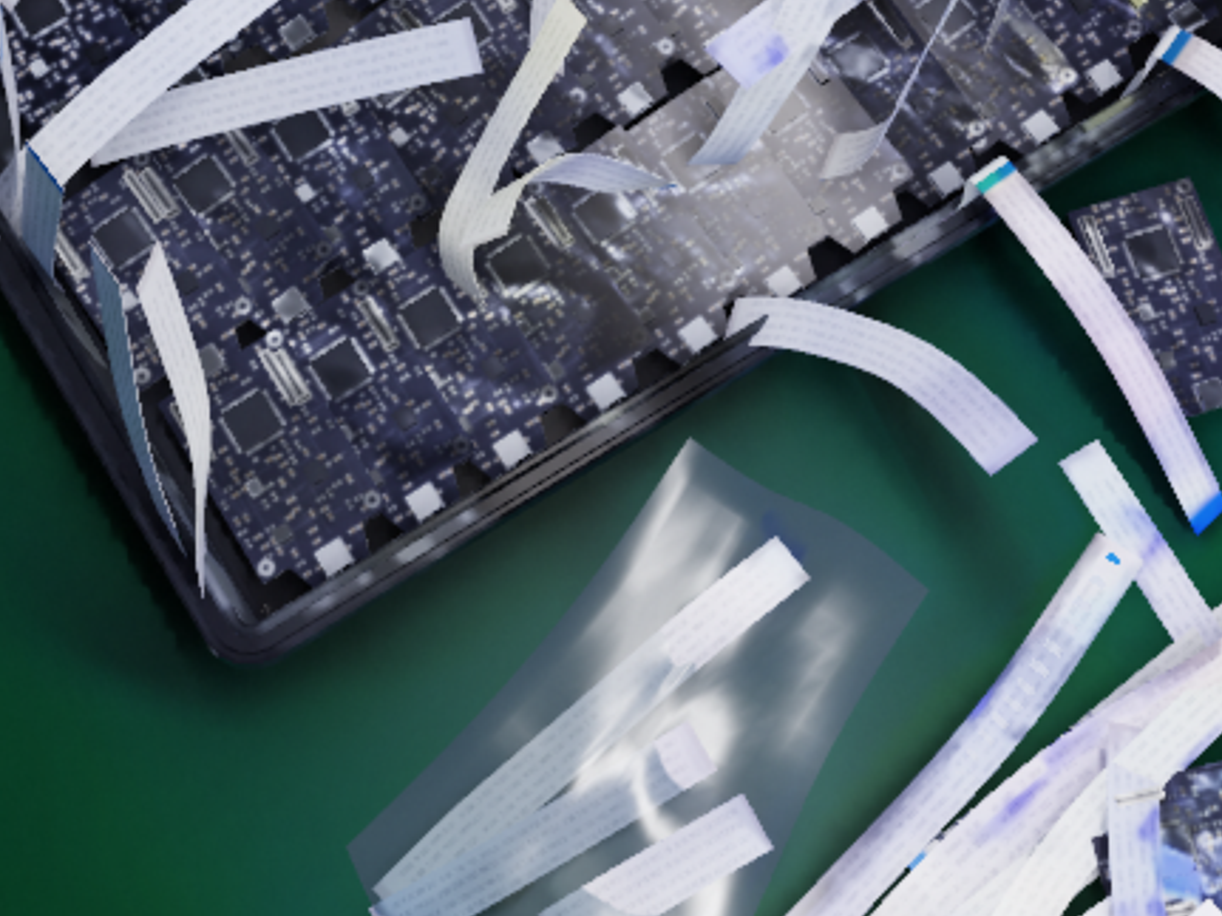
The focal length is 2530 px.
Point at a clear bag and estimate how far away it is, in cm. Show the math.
Location: (687, 744)
Endpoints: (527, 660), (774, 867)
Apparent size = sqrt((774 - 527)^2 + (867 - 660)^2) = 322 px
Actual size ≈ 9.0 cm
Depth = focal length * actual size / apparent size = 2530 * 9.0 / 322 = 70.7 cm
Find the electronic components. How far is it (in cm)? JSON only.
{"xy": [877, 24], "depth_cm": 78.9}
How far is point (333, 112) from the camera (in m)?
0.765
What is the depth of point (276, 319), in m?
0.741
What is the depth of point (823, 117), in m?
0.773
